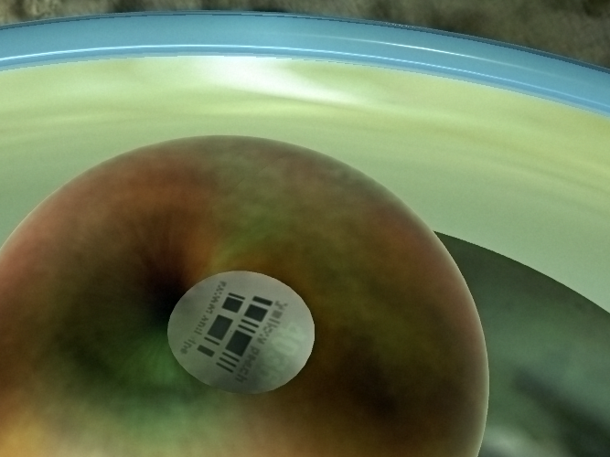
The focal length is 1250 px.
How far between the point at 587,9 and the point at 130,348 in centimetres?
12.4

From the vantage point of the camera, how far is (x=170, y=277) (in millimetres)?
141

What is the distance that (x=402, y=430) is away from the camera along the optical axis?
0.141m

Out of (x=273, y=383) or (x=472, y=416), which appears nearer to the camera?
(x=273, y=383)

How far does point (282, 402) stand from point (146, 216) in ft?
0.089

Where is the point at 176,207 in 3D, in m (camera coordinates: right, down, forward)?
(-0.015, -0.002, 0.142)

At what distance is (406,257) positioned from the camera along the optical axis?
148mm

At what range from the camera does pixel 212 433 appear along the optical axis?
13.2cm

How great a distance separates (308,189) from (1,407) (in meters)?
0.043

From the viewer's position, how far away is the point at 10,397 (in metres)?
0.139

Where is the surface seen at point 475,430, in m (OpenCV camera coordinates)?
(0.021, 0.025, 0.154)

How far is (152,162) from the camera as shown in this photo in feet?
0.490

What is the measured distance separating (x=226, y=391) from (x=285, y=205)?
0.077 ft

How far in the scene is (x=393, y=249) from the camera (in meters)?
0.147

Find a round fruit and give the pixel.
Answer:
(197,399)

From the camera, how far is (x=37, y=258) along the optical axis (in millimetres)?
144
